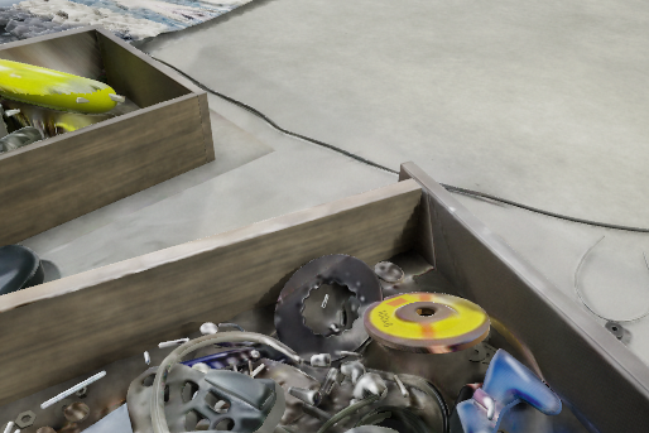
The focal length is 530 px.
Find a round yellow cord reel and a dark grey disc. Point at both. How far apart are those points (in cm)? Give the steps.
Round yellow cord reel: pixel (19, 76), depth ≈ 67.8 cm
Dark grey disc: pixel (293, 299), depth ≈ 49.2 cm
Difference across the image ≈ 44.2 cm
Depth difference = 67.8 - 49.2 = 18.6 cm
Distance = sqrt(difference across the image^2 + depth difference^2) = sqrt(44.2^2 + 18.6^2) = 48.0 cm
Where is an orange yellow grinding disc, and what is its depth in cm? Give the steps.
Location: (407, 331)
Edge pixels: (362, 318), (489, 327)
Size in the image = sqrt((489 - 362)^2 + (327 - 318)^2) = 127 px
Real size ≈ 10.6 cm
Distance = focal length * real size / size in the image = 530 * 10.6 / 127 = 44.2 cm
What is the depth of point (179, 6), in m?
1.24
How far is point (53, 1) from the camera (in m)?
1.19
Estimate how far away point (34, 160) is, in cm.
58.2
